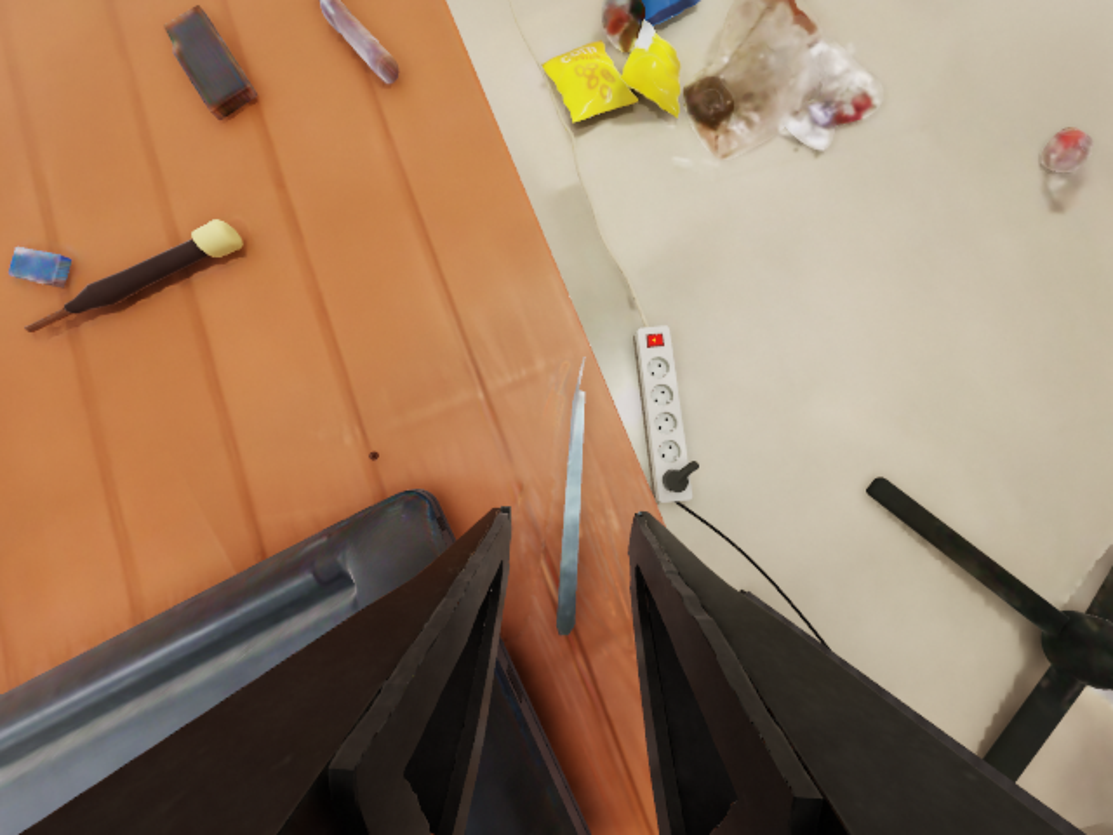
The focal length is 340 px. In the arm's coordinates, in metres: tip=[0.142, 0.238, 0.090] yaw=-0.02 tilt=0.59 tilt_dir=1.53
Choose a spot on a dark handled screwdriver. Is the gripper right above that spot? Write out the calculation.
Dark handled screwdriver: at (131, 280)
Spot straight below the gripper: (566, 502)
Offset right in the image ≈ -0.205 m
Offset up in the image ≈ 0.093 m
Image right, in the arm's axes = (cos(yaw), sin(yaw)) = (cos(-0.02), sin(-0.02)) = (1.000, -0.020)
Image up, in the arm's axes = (-sin(yaw), cos(yaw)) = (0.020, 1.000)
Move = offset right · image right + offset up · image up = -0.205 · (1.000, -0.020) + 0.093 · (0.020, 1.000) = (-0.203, 0.097) m
Goal = tip + move = (0.142, 0.238) + (-0.203, 0.097) = (-0.061, 0.335) m
Distance to move = √((-0.203)² + 0.097²) = 0.225 m
Lined up (within 0.02 m)? 0.225 ≥ 0.02, so no
